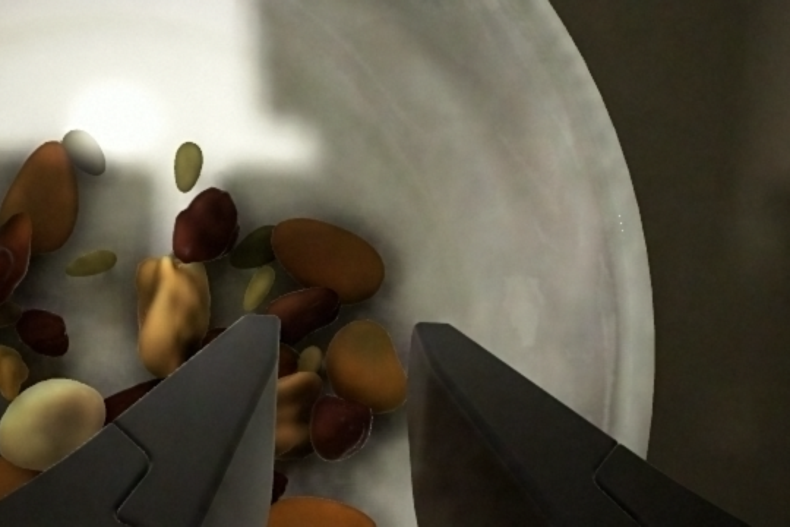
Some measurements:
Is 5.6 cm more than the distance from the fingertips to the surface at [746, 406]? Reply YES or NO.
NO
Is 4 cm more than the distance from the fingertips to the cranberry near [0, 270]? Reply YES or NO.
NO
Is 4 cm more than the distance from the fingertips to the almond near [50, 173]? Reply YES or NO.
NO
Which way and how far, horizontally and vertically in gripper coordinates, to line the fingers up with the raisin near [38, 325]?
5.2 cm left, 2.3 cm down
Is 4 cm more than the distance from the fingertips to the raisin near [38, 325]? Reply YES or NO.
NO
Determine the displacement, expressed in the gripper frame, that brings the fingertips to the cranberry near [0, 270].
5.6 cm left, 1.1 cm down, 5.0 cm forward
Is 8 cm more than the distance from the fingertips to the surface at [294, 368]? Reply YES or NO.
YES
